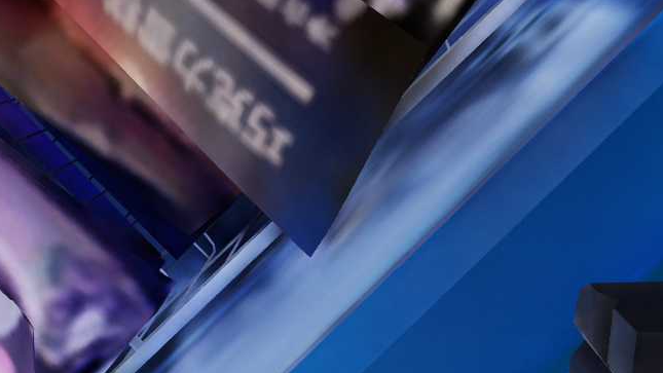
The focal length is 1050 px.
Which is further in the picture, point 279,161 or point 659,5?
point 279,161

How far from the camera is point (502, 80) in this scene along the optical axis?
1.120ft

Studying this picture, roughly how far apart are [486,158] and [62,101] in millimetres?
163

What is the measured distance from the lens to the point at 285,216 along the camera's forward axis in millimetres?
326

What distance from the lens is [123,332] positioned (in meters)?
0.348

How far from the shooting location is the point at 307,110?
12.50 inches

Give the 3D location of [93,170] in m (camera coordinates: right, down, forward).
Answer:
(-0.091, -0.006, 0.396)

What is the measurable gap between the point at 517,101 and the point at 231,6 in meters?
0.089

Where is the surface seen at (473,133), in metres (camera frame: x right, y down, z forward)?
(0.040, -0.015, 0.303)

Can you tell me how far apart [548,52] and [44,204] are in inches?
6.38

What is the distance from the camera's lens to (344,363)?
0.757 feet

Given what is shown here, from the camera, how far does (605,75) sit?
238 mm

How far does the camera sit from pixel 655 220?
22.5 cm

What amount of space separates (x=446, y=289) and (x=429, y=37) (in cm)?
12.6

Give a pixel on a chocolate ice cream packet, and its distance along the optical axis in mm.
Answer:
[317, 81], 317 mm

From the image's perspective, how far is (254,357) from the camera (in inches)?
11.39
